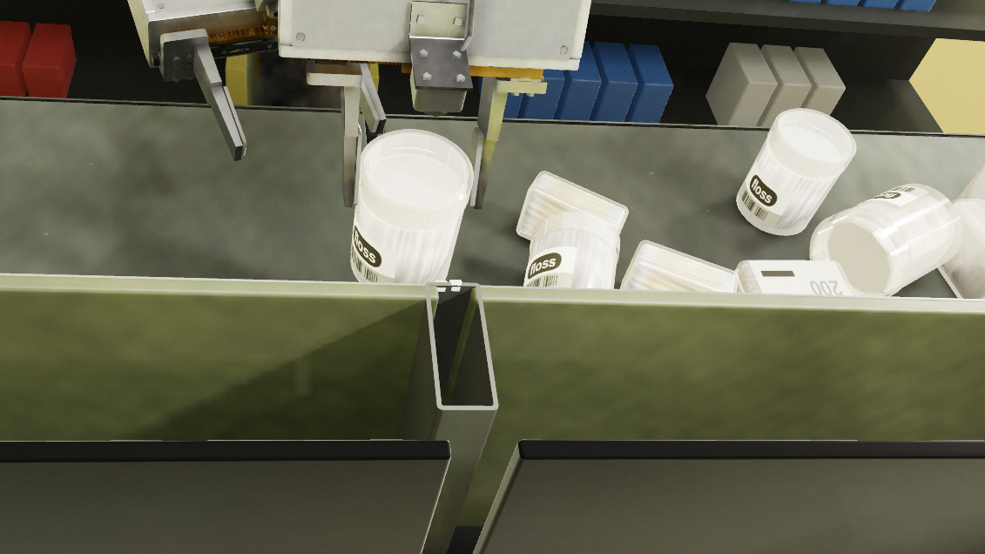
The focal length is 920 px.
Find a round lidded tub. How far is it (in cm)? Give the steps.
Location: (772, 211)
Edges: (747, 174), (816, 210)
Apparent size = √((816 − 747)² + (210 − 174)²) = 78 px
Physical size ≈ 6.0 cm
Distance from the camera = focal length × physical size / apparent size = 920 × 6.0 / 78 = 70.8 cm
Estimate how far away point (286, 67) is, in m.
1.036
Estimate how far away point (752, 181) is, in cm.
73.2
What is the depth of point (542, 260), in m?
0.622
